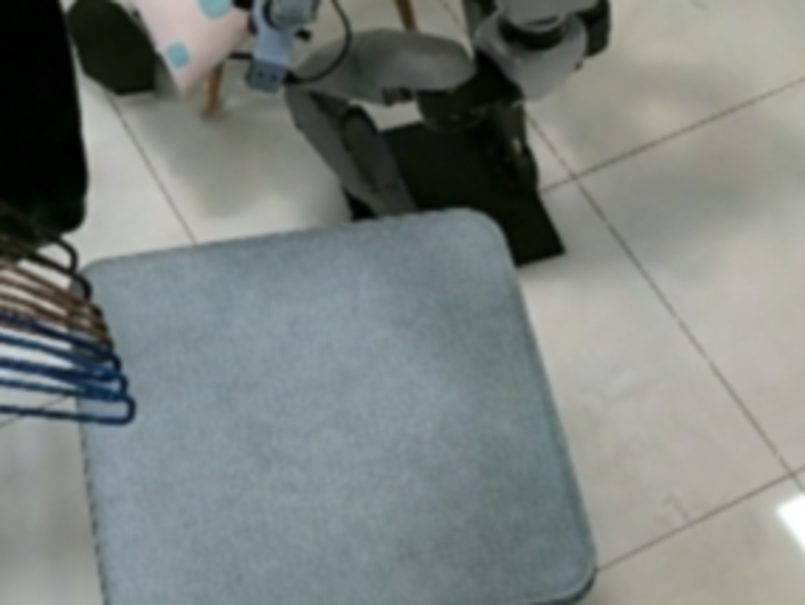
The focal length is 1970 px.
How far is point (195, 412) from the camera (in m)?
2.493
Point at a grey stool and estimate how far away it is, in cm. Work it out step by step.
Location: (372, 406)
Edges: (87, 489), (559, 417)
Apparent size = sqrt((559 - 87)**2 + (489 - 417)**2) = 477 px
Physical size ~ 60.2 cm
Depth = focal length * physical size / apparent size = 1970 * 60.2 / 477 = 248.6 cm
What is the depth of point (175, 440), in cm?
246.9
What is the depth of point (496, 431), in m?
2.483
